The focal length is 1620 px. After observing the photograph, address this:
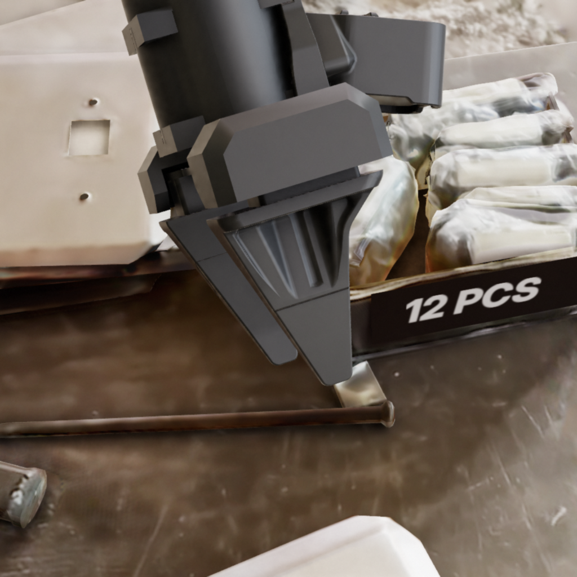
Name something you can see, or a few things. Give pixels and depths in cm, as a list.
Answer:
- plastic-wrapped packet (533,193): 78.2 cm
- long thin metal rod (199,424): 76.7 cm

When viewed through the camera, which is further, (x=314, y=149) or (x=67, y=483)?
(x=67, y=483)

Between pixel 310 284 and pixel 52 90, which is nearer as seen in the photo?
pixel 310 284

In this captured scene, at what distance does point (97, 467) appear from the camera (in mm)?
763

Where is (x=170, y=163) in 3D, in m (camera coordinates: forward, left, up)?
(0.666, 0.048, 0.051)

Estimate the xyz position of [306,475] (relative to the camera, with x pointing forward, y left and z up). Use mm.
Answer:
(756, -8, -87)

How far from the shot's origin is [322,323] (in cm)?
57.0

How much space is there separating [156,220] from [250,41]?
227 mm

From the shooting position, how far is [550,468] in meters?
0.75

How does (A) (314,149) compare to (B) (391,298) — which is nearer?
(A) (314,149)

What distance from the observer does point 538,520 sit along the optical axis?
737 mm

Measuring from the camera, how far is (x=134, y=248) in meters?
0.79

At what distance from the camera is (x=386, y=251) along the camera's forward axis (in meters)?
0.79

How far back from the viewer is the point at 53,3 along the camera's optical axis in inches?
36.25

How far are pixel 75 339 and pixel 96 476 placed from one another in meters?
0.08

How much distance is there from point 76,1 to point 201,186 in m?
0.41

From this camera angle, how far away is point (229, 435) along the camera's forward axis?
2.531 ft

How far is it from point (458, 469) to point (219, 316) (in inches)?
5.77
